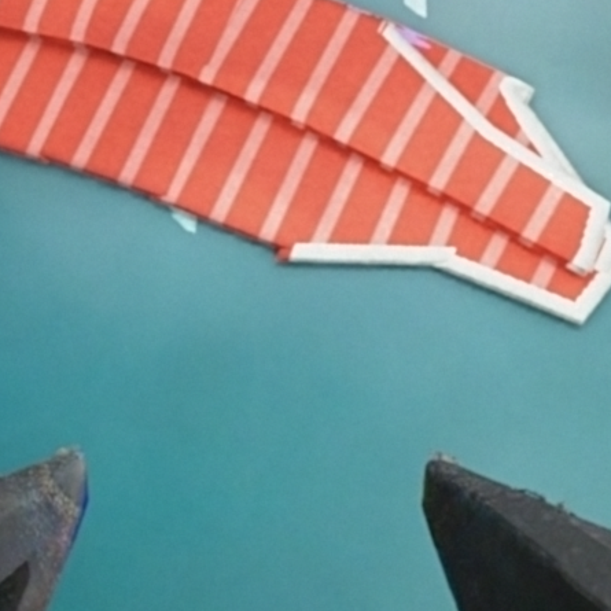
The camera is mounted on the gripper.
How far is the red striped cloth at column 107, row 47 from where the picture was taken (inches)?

15.8 inches.

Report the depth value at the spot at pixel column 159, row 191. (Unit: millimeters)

386 millimeters.

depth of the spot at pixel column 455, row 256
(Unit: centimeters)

38.3 centimeters.

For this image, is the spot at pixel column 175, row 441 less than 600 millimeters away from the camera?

Yes.

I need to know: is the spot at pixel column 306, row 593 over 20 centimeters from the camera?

Yes.

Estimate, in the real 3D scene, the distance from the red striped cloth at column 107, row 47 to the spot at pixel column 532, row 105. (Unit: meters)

0.223 meters.

